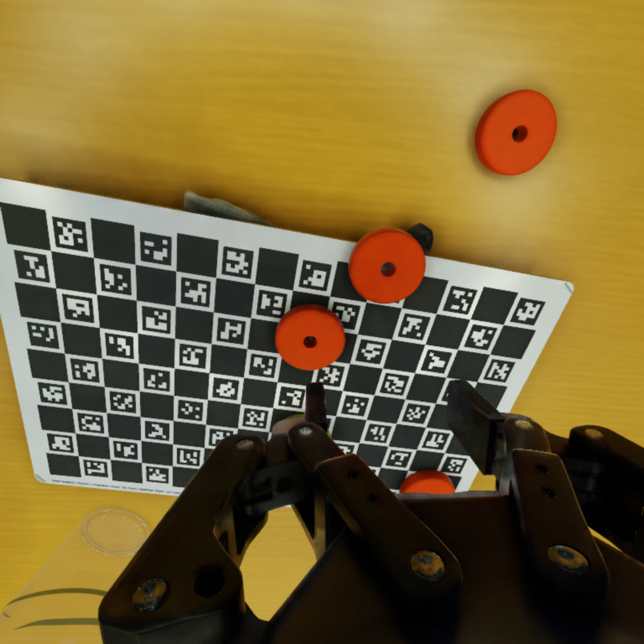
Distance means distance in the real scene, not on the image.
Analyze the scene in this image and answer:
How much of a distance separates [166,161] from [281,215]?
6.3 cm

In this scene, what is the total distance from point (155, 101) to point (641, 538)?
0.800ft

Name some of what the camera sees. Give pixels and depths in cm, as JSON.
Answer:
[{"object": "orange disc", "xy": [516, 104], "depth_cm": 17.9}]

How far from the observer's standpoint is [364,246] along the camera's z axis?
0.180 metres

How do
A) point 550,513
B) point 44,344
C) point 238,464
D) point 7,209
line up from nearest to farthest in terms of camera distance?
1. point 550,513
2. point 238,464
3. point 7,209
4. point 44,344

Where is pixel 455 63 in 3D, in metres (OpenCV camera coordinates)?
(0.064, -0.123, 0.180)

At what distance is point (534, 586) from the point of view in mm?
69

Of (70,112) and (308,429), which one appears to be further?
(70,112)

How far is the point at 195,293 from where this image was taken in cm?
19.8

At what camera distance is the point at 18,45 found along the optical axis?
0.554 ft

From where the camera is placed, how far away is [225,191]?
0.646 feet

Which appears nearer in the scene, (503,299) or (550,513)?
(550,513)

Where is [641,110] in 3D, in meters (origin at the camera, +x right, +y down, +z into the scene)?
(0.162, -0.108, 0.192)

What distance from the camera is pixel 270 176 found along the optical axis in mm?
195

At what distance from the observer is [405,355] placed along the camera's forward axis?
220mm

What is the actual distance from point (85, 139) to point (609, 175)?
0.889ft

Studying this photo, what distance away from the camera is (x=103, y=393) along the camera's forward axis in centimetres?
22.5

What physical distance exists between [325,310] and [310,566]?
9.41 inches
